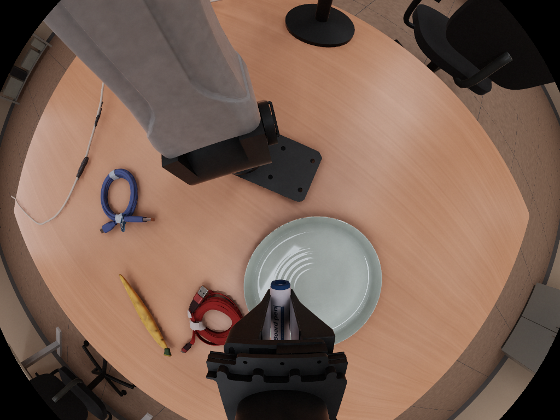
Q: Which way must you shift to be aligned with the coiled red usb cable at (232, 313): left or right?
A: left
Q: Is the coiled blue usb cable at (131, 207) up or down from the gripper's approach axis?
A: up
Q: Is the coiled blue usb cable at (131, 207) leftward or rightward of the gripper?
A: left
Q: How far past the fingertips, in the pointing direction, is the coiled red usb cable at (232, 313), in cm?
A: 6.6 cm
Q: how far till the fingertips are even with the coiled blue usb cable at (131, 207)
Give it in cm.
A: 6.9 cm
